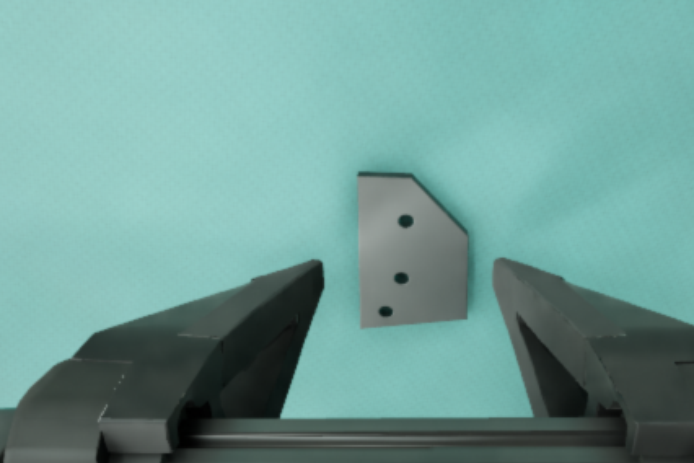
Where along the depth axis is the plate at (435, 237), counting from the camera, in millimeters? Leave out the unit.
190
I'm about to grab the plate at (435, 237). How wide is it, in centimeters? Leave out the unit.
3.7
